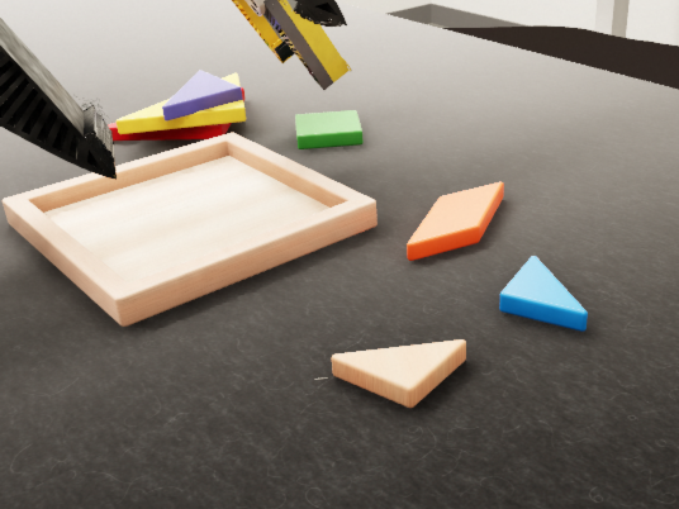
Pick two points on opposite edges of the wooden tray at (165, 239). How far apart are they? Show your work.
True size: about 12.6 cm
Edge pixels: (54, 265), (339, 182)
Size in pixels = sqrt((339 - 54)^2 + (265 - 182)^2) = 297 px
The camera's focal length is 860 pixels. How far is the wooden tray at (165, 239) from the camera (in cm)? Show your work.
Depth = focal length * true size / size in pixels = 860 * 12.6 / 297 = 36.5 cm
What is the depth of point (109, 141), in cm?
22.4
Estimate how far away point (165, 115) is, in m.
0.462
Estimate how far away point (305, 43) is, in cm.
43.0
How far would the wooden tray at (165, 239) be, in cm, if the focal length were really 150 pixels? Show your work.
Depth = focal length * true size / size in pixels = 150 * 12.6 / 297 = 6.4 cm
